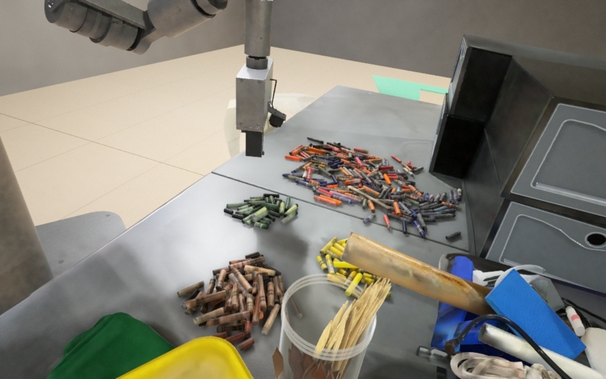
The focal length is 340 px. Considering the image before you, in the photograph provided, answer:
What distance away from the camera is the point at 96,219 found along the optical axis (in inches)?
42.09

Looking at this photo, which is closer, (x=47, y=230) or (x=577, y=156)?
(x=577, y=156)

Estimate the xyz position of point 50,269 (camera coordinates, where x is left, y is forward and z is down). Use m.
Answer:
(0.576, 0.783, 0.183)

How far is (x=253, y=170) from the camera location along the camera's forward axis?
769 mm

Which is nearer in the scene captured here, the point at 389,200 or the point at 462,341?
the point at 462,341

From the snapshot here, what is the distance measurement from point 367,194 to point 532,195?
31.2 cm

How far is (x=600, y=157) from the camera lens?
40.8cm

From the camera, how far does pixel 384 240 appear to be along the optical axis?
0.600 metres

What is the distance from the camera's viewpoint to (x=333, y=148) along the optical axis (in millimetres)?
882

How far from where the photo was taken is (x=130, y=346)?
1.165ft

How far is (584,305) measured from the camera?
1.528 ft

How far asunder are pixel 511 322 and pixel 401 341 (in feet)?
0.440

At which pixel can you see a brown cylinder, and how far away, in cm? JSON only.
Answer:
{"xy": [379, 261], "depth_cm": 39.3}

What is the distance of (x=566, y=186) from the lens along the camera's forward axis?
435mm

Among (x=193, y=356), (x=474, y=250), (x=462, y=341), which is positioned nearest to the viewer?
(x=193, y=356)

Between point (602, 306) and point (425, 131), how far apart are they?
0.731 metres

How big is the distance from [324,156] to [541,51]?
55.4 cm

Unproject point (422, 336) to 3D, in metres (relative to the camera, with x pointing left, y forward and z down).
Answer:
(-0.153, 0.439, 0.188)
